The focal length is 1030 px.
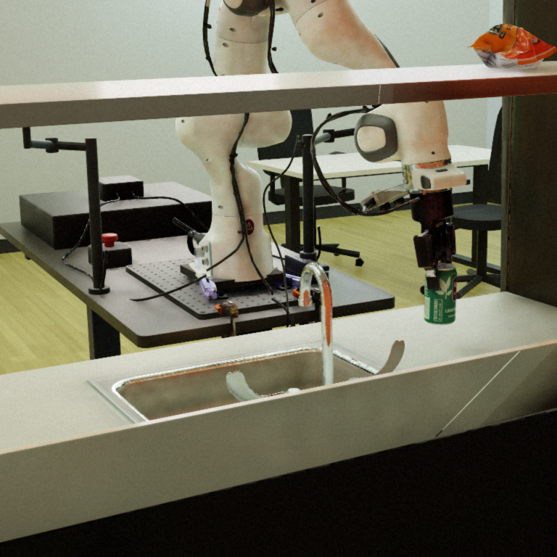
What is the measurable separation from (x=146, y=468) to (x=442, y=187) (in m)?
0.747

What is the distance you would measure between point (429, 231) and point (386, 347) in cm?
24.4

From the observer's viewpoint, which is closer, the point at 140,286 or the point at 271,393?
the point at 271,393

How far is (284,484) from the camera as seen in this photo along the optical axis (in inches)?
53.89

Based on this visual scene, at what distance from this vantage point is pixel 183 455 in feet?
4.233

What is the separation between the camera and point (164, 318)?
2114 mm

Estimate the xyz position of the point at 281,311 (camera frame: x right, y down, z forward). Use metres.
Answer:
(0.005, 0.069, 2.156)

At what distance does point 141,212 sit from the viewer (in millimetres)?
2781

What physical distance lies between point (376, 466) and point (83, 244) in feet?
4.882

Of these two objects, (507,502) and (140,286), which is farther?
(140,286)

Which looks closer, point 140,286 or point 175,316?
point 175,316

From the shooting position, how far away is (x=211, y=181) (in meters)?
2.217

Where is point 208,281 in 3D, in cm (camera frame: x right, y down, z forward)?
(-15.1, 0.7, 223.1)

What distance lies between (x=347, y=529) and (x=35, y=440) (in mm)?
465

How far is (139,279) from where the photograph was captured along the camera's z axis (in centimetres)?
239.5

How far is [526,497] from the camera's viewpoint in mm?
1582

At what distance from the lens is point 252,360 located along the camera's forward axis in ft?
6.094
